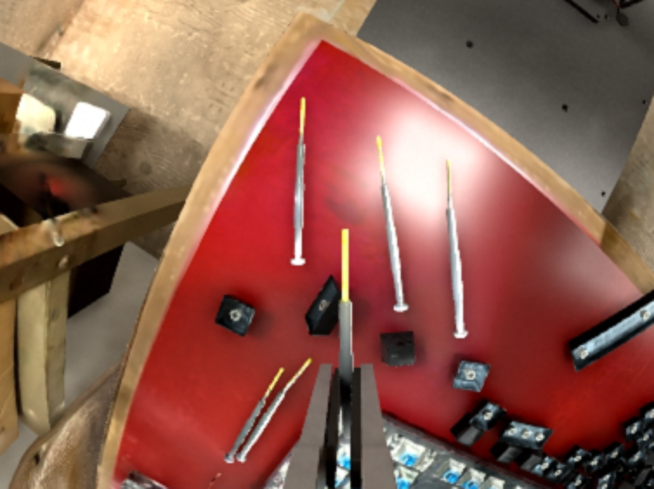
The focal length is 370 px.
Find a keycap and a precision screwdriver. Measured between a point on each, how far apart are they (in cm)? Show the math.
Keycap: at (394, 345), depth ≈ 18.8 cm
Precision screwdriver: at (281, 394), depth ≈ 20.6 cm
Gap in the image plane ≈ 7.0 cm
Depth gap = 20.6 - 18.8 = 1.8 cm
Total distance = √(gap in the image plane² + depth gap²) = √(7.0² + 1.8²) = 7.2 cm
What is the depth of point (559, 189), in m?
0.169
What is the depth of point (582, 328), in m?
0.197
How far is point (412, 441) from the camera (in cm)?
20.5
